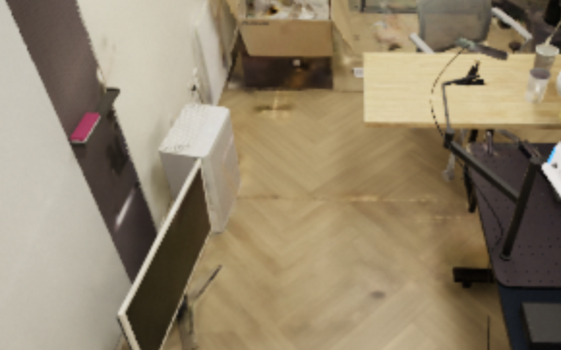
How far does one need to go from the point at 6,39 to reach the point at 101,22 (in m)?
0.560

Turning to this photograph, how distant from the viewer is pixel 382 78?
91.66 inches

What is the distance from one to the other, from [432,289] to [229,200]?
103.8 cm

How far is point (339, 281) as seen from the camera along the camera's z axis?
2.412 meters

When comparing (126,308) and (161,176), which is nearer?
(126,308)

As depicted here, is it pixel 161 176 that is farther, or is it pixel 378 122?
pixel 161 176

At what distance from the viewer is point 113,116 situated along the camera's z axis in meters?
2.085

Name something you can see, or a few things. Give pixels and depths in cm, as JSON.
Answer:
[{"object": "office chair", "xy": [457, 20], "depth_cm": 269.0}, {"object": "white cup", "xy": [534, 82], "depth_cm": 205.1}, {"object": "screen", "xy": [165, 287], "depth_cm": 209.5}, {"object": "small computer", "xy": [556, 327], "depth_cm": 132.0}]

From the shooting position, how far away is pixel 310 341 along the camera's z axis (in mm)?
2226

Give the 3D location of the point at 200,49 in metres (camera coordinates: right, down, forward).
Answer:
(-0.443, -0.704, 3.037)

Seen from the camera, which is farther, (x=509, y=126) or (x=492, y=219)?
(x=509, y=126)

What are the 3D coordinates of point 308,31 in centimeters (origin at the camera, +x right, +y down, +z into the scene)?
(16.6, -83.8, 311.9)

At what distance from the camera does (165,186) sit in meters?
2.709

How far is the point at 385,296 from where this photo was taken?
7.659 ft

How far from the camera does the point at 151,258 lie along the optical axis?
1.926 metres

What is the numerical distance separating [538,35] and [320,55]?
1.420 m

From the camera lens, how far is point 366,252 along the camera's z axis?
2.508m

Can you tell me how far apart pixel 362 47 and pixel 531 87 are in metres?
1.810
